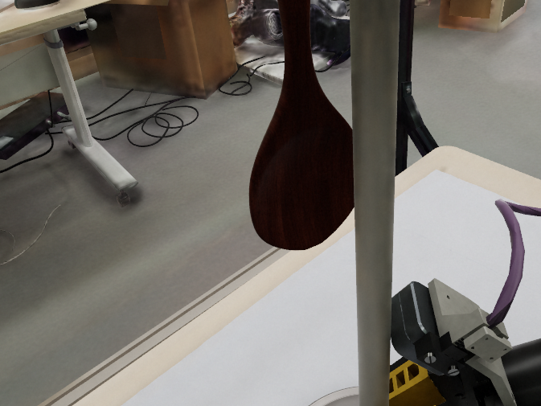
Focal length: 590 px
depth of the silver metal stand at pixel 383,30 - 221 millimetres
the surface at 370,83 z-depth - 234 millimetres
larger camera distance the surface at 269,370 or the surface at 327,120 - the surface at 269,370
